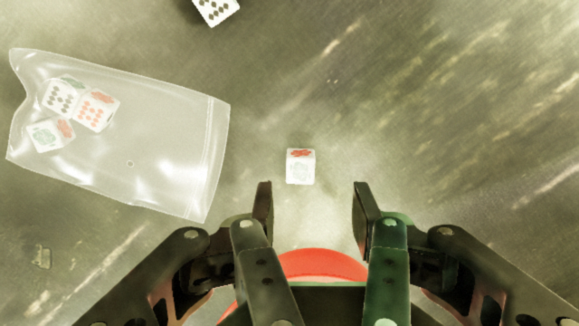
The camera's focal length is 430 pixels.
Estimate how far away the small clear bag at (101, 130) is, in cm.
22.3
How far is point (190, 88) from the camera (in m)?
0.237
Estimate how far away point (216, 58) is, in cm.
23.1
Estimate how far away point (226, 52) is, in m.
0.230
